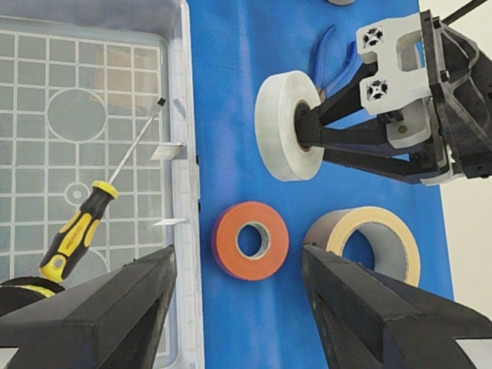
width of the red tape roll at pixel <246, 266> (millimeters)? Approx. 76 millimeters.
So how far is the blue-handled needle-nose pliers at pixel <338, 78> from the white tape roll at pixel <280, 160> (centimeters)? Approx. 24.6 centimeters.
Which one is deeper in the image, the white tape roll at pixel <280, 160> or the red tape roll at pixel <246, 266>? The red tape roll.
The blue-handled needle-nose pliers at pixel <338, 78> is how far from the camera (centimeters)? Approx. 45.9 centimeters.
